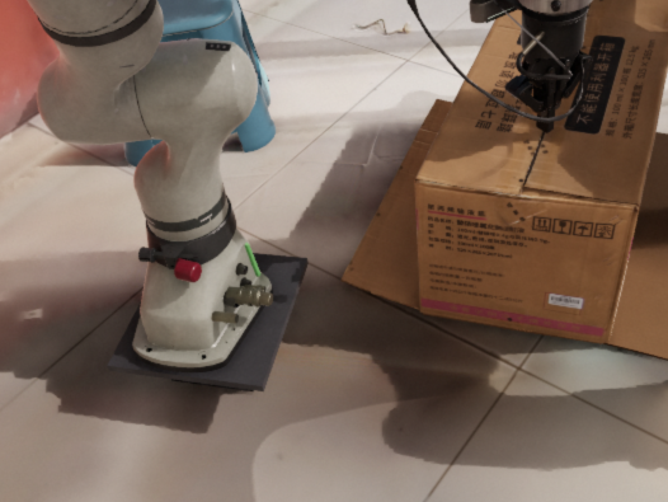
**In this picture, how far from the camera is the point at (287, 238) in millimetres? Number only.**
1367

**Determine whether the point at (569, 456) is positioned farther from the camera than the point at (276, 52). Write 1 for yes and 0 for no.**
0

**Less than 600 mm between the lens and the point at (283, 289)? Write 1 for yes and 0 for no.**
0

